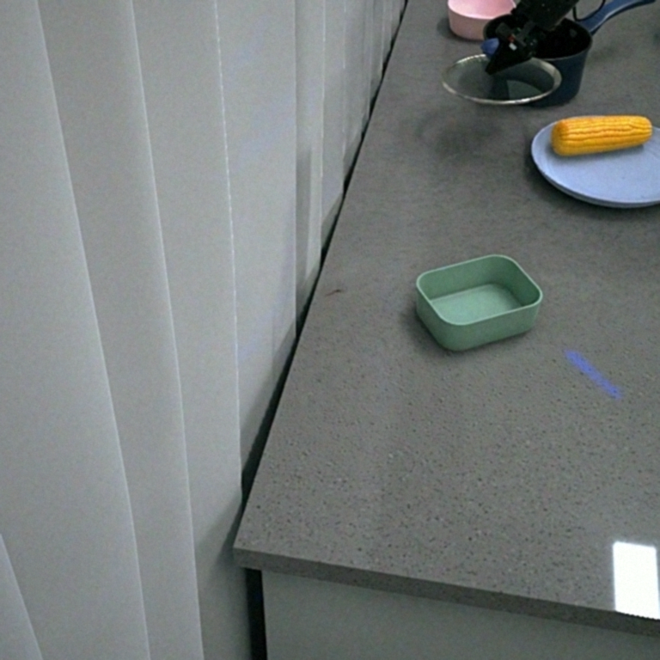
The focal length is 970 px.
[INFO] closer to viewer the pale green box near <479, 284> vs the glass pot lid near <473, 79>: The pale green box.
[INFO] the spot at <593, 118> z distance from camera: 1.39 metres.
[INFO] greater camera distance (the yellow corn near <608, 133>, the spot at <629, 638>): The yellow corn near <608, 133>.
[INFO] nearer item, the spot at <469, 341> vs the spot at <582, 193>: The spot at <469, 341>.
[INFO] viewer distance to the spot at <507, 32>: 1.31 metres.
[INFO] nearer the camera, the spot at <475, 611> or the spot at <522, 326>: The spot at <475, 611>.
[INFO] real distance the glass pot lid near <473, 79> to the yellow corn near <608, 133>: 0.21 metres.
